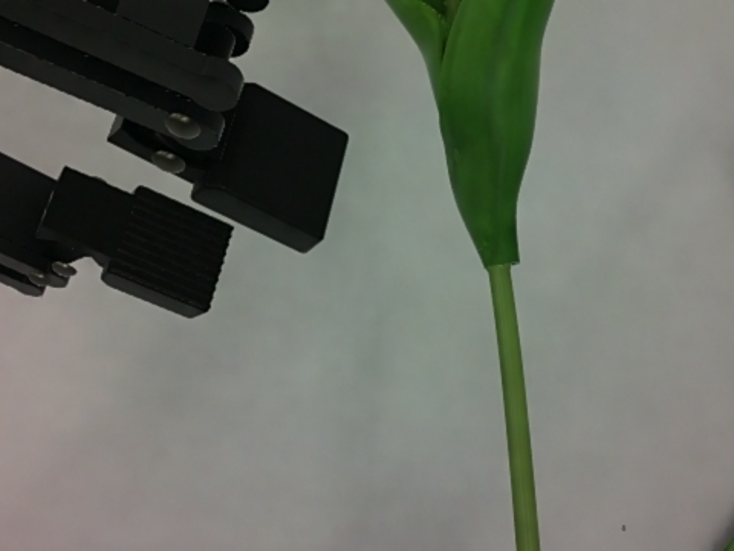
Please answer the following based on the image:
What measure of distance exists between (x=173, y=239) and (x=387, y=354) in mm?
175

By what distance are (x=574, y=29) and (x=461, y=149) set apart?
21.2 cm

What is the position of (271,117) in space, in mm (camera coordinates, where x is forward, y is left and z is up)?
(133, 14, 23)

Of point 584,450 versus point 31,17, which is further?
point 584,450

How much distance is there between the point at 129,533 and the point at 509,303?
0.18 metres

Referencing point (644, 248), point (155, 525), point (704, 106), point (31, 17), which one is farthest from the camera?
point (704, 106)

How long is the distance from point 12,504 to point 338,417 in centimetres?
11.9

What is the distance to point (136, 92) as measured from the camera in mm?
111

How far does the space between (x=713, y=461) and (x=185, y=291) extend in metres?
0.22

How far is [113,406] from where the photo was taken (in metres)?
0.33

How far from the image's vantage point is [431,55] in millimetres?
203

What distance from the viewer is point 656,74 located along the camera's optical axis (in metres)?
0.38

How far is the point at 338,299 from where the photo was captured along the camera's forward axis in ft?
1.13

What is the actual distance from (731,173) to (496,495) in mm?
155

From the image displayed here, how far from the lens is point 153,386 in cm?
33.6

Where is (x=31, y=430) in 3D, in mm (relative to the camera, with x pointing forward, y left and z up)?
(332, 122, -56)

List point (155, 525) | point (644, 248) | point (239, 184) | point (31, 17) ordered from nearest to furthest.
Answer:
1. point (31, 17)
2. point (239, 184)
3. point (155, 525)
4. point (644, 248)

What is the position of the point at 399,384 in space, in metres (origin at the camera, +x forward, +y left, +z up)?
(0.331, -0.012, -0.039)

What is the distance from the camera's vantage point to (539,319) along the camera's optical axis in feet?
1.11

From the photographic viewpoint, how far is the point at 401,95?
14.91 inches

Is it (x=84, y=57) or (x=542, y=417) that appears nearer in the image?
(x=84, y=57)

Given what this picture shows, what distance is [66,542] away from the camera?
315 mm

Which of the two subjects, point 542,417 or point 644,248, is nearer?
point 542,417
